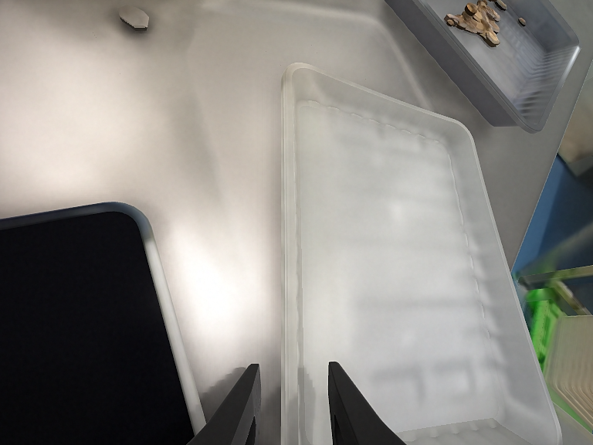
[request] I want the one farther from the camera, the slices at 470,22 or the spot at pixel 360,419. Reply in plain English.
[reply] Of the slices at 470,22 and the spot at pixel 360,419, the one sitting further away is the slices at 470,22.
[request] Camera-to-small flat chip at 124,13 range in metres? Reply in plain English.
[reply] The small flat chip at 124,13 has a depth from the camera of 0.130 meters.
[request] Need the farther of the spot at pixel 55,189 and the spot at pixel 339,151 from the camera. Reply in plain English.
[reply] Between the spot at pixel 55,189 and the spot at pixel 339,151, the object deeper in the scene is the spot at pixel 339,151.
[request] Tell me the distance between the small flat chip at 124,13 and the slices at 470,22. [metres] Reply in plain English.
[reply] Measured point to point, the small flat chip at 124,13 and the slices at 470,22 are 0.296 meters apart.
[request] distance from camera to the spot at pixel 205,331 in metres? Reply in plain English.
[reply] The picture puts the spot at pixel 205,331 at a depth of 0.106 meters.
